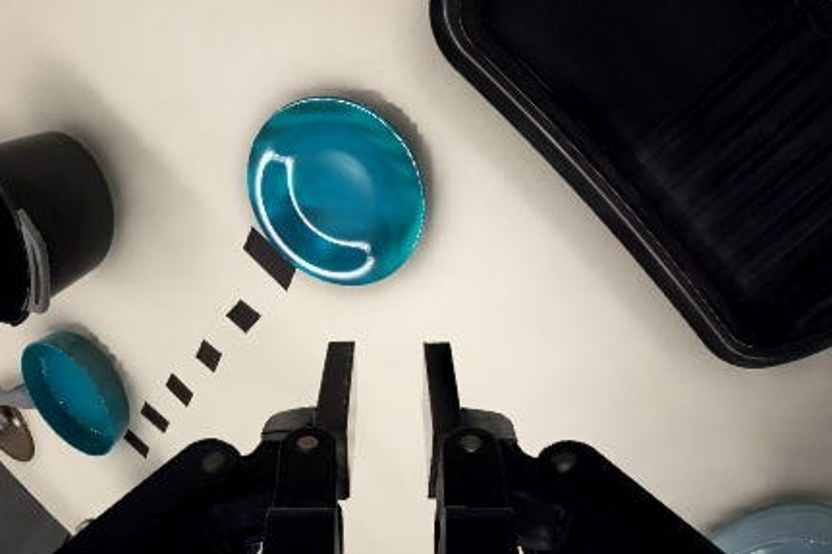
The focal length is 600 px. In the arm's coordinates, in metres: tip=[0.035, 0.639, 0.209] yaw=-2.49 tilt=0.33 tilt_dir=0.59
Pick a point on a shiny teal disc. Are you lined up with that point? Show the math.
Shiny teal disc: at (309, 153)
Spot straight below the gripper: (488, 209)
Gap right in the image ≈ -0.094 m
Gap up in the image ≈ 0.022 m
Image right, in the arm's axes = (cos(yaw), sin(yaw)) = (cos(-2.49), sin(-2.49)) = (-0.795, -0.606)
Image up, in the arm's axes = (-sin(yaw), cos(yaw)) = (0.606, -0.795)
Move = gap right * image right + gap up * image up = -0.094 * (-0.795, -0.606) + 0.022 * (0.606, -0.795) = (0.088, 0.039) m
Target = tip + move = (0.035, 0.639) + (0.088, 0.039) = (0.123, 0.678) m
Length of the move = sqrt(0.088^2 + 0.039^2) = 0.096 m
Lined up (within 0.02 m)? 0.096 >= 0.02, so no
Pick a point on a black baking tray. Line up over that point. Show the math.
Black baking tray: at (570, 29)
Spot straight below the gripper: (488, 209)
Gap right in the image ≈ 0.034 m
Gap up in the image ≈ 0.090 m
Image right, in the arm's axes = (cos(yaw), sin(yaw)) = (cos(-2.49), sin(-2.49)) = (-0.795, -0.606)
Image up, in the arm's axes = (-sin(yaw), cos(yaw)) = (0.606, -0.795)
Move = gap right * image right + gap up * image up = 0.034 * (-0.795, -0.606) + 0.090 * (0.606, -0.795) = (0.028, -0.092) m
Target = tip + move = (0.035, 0.639) + (0.028, -0.092) = (0.063, 0.547) m
Length of the move = sqrt(0.028^2 + (-0.092)^2) = 0.096 m
Lined up already (within 0.02 m)? 0.096 >= 0.02, so no
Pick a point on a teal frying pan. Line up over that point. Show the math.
Teal frying pan: at (85, 410)
Spot straight below the gripper: (488, 209)
Gap right in the image ≈ -0.340 m
Gap up in the image ≈ -0.213 m
Image right, in the arm's axes = (cos(yaw), sin(yaw)) = (cos(-2.49), sin(-2.49)) = (-0.795, -0.606)
Image up, in the arm's axes = (-sin(yaw), cos(yaw)) = (0.606, -0.795)
Move = gap right * image right + gap up * image up = -0.340 * (-0.795, -0.606) + (-0.213) * (0.606, -0.795) = (0.141, 0.375) m
Target = tip + move = (0.035, 0.639) + (0.141, 0.375) = (0.176, 1.014) m
Length of the move = sqrt(0.141^2 + 0.375^2) = 0.401 m
Lined up already (within 0.02 m)? 0.401 >= 0.02, so no
